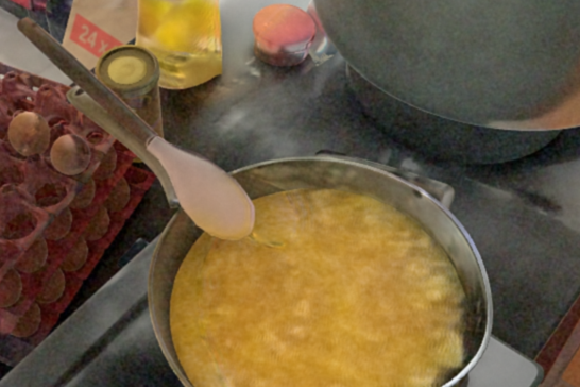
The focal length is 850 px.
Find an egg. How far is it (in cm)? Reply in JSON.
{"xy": [30, 131], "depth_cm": 88.4}
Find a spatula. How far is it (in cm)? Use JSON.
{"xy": [219, 213], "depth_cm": 75.7}
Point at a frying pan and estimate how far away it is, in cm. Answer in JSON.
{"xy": [346, 171], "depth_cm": 80.7}
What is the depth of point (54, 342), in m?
0.799
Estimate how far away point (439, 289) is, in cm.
75.1
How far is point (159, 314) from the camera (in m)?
0.721
